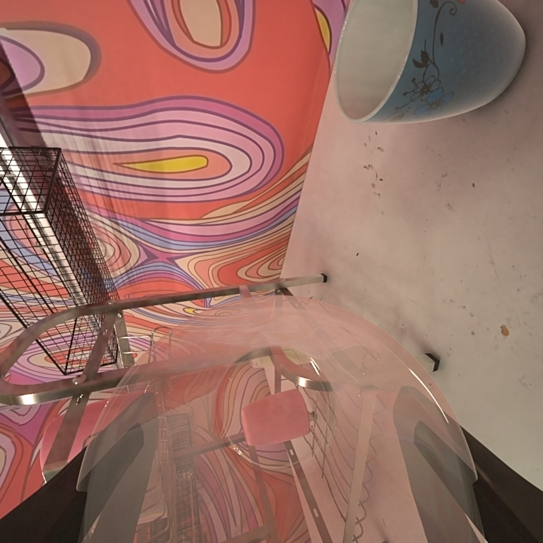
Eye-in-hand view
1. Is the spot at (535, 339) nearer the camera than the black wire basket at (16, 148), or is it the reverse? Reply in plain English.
Between the spot at (535, 339) and the black wire basket at (16, 148), the one closer to the camera is the spot at (535, 339).
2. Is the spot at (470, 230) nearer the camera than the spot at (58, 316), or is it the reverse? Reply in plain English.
Between the spot at (470, 230) and the spot at (58, 316), the one closer to the camera is the spot at (470, 230).
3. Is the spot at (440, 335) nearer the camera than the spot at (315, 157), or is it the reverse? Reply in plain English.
Between the spot at (440, 335) and the spot at (315, 157), the one closer to the camera is the spot at (440, 335).
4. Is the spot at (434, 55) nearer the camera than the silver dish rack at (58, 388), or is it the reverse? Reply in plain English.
Between the spot at (434, 55) and the silver dish rack at (58, 388), the one closer to the camera is the spot at (434, 55).
